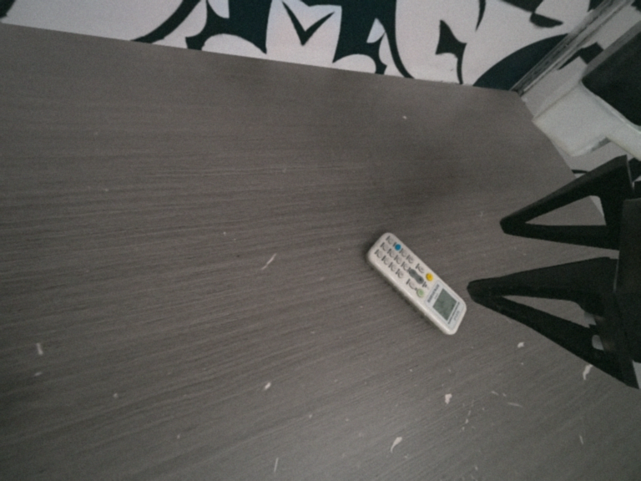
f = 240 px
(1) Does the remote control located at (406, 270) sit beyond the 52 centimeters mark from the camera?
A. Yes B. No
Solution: B. No
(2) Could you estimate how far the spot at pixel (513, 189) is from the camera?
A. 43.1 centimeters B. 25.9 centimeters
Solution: A. 43.1 centimeters
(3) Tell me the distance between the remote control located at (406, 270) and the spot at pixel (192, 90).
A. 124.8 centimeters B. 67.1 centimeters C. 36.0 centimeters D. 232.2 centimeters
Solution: C. 36.0 centimeters
